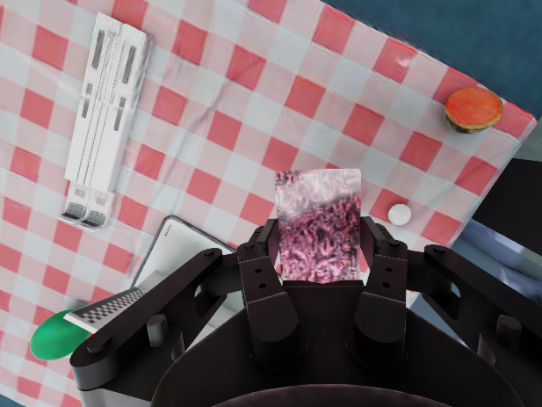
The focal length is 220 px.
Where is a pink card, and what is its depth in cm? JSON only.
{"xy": [310, 207], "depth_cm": 15.2}
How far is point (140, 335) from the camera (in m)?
0.07
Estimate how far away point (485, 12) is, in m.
0.25
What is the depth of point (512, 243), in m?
0.76
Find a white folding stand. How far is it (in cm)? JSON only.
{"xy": [109, 105], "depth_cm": 27.7}
